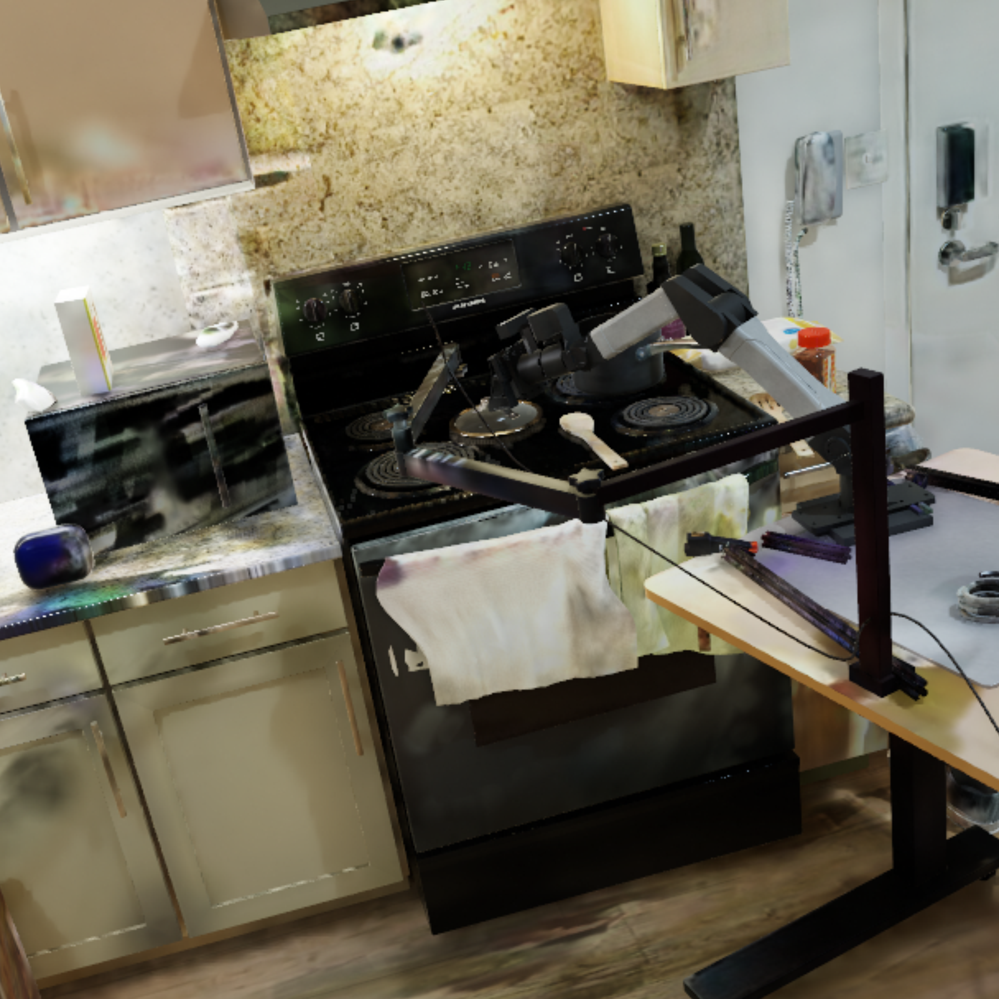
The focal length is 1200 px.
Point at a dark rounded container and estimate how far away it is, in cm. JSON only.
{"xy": [74, 555], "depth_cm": 206.0}
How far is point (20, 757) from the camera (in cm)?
211.3
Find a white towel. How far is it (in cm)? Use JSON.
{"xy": [509, 619], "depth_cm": 199.3}
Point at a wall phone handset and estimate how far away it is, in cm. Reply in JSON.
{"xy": [823, 155], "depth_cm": 251.2}
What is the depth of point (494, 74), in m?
2.40
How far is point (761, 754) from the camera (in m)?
2.27
